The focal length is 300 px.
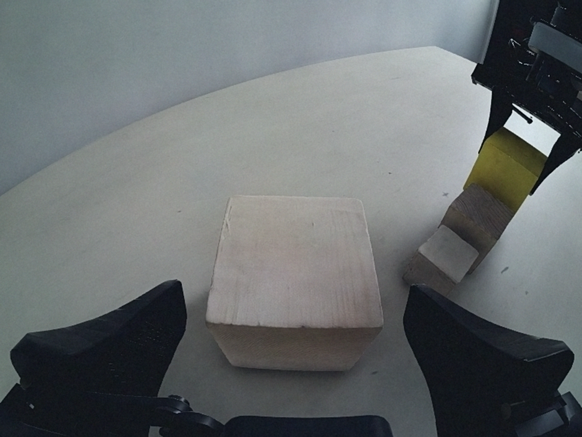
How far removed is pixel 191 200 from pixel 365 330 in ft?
0.715

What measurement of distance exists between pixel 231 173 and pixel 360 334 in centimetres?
23.1

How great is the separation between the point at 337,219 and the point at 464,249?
11.2 centimetres

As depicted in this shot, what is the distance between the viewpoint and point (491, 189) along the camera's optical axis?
233 millimetres

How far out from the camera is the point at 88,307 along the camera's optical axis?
198mm

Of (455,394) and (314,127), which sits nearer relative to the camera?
(455,394)

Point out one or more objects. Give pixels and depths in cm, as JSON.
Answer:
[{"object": "smallest light wooden cube", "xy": [450, 265], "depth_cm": 18.7}, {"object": "largest pale wooden cube", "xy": [306, 249], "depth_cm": 14.7}]

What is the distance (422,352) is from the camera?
0.329 ft

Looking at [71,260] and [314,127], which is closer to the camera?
[71,260]

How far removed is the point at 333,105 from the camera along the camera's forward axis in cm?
42.2

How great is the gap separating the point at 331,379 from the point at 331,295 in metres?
0.084

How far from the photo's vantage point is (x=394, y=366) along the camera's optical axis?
178 millimetres

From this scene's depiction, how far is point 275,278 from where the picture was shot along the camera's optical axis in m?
0.135

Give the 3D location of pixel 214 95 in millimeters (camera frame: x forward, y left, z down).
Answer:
(447, 126, -202)

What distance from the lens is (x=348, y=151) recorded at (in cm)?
34.1

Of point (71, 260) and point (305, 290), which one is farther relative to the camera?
point (71, 260)

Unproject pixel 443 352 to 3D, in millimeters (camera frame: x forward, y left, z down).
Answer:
(85, -52, 46)

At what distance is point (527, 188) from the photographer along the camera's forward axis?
0.200 metres
